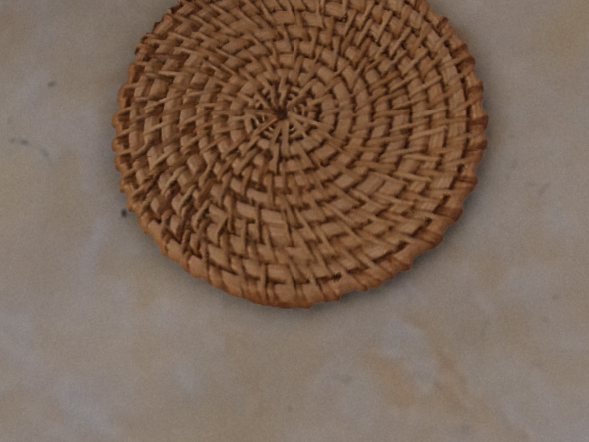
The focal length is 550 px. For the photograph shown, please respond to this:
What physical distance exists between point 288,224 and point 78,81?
0.085 metres

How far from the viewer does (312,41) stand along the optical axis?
166 millimetres

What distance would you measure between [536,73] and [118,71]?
0.125 m

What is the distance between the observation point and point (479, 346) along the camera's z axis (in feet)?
0.496

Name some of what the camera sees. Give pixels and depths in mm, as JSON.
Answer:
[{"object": "light brown coaster", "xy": [307, 74], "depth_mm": 164}]

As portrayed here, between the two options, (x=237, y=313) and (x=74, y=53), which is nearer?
(x=237, y=313)

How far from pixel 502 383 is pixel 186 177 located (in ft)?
0.323

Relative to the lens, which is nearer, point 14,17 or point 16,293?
point 16,293

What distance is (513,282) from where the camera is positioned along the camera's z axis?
0.155m

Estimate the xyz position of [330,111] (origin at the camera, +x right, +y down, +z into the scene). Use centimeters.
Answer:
(1.0, -3.1, 16.1)

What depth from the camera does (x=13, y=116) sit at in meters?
0.169

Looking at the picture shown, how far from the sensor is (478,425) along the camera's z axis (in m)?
0.146

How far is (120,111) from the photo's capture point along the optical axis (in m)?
0.162

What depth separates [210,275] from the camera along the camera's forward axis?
0.491 feet

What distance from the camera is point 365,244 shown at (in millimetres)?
151

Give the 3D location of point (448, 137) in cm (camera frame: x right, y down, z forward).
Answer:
(4.1, -2.3, 15.9)

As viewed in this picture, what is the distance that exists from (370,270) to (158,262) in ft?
0.194

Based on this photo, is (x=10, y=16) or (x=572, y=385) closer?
(x=572, y=385)
